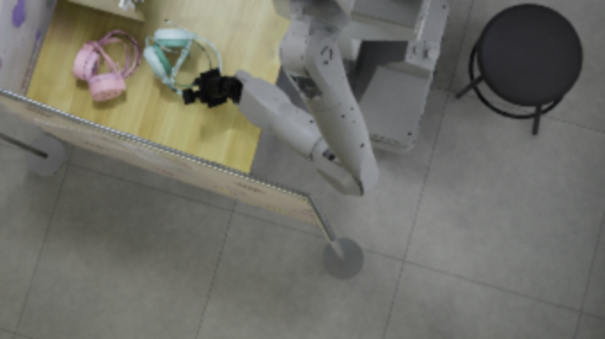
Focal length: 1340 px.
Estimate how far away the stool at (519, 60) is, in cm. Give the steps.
Actual size ~ 32.0 cm
Edges: (477, 41), (573, 85)
Size in the image = sqrt((573 - 477)**2 + (85 - 41)**2) = 106 px
Distance = focal length * actual size / size in the image = 1340 * 32.0 / 106 = 404.5 cm
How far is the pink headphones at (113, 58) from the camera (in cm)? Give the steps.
Actual size ~ 18.5 cm
Edges: (87, 81), (136, 40)
Size in the image = sqrt((136 - 87)**2 + (81 - 40)**2) = 64 px
Distance = focal length * actual size / size in the image = 1340 * 18.5 / 64 = 387.3 cm
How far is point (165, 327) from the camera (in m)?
4.515
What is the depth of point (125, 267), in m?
4.567
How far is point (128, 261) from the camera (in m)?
4.569
